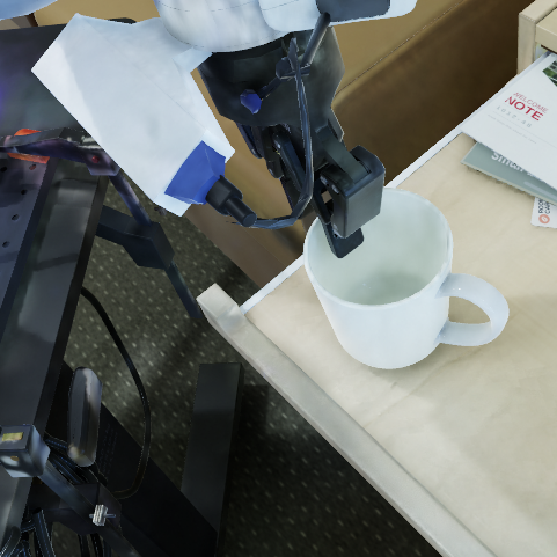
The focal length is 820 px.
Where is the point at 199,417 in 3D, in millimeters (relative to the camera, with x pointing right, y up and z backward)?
(-121, -214, -1287)

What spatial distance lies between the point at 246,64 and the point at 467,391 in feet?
0.905

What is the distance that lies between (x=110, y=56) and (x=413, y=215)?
230mm

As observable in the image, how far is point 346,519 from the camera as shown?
4.007ft

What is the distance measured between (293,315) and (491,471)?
0.179 meters

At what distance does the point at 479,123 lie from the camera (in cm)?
65.8

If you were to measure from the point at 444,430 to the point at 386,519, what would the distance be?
72.2cm

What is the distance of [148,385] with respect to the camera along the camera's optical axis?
4.670 ft

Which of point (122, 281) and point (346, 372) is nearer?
point (346, 372)

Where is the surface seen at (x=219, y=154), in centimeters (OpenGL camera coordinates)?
(-2.5, 5.2, -34.7)

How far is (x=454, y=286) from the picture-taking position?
0.481 m

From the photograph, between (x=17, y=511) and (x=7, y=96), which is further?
(x=7, y=96)

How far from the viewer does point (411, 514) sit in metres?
0.505

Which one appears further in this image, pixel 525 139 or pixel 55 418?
pixel 55 418

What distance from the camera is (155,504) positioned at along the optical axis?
0.958 m

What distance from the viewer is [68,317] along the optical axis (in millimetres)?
603

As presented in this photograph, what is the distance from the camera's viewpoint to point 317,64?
1.311 ft
